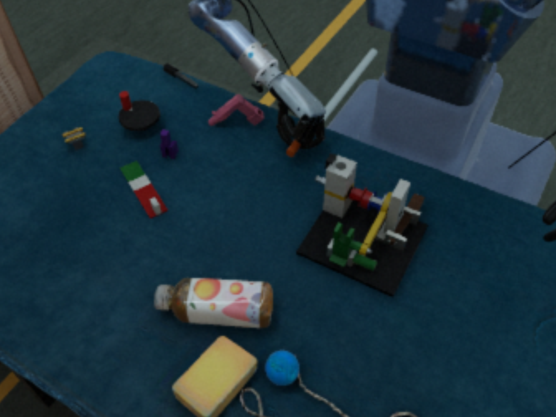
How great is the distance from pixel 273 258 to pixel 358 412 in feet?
0.95

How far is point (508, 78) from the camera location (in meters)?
2.37

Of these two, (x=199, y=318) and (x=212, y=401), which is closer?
(x=212, y=401)

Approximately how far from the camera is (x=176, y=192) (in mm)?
1098

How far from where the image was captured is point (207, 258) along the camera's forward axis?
1005mm

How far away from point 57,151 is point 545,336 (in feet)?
3.10

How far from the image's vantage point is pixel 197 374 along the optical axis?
84.2 centimetres

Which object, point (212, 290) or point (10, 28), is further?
point (10, 28)

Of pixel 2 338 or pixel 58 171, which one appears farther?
pixel 58 171

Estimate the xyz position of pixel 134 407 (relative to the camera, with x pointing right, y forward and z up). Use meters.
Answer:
(-0.208, 0.846, -0.289)

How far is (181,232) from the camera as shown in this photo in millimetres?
1041

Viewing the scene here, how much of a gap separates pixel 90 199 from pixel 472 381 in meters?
0.73

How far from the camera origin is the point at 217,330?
0.92 m

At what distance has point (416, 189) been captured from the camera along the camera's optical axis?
1.10 metres

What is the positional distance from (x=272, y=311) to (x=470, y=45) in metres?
0.58

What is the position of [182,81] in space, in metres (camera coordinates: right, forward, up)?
(-0.213, 1.298, 0.282)

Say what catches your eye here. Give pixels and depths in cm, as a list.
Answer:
- handwheel (146, 110): 119.0 cm
- yellow block (204, 386): 83.2 cm

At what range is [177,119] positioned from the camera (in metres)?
1.22
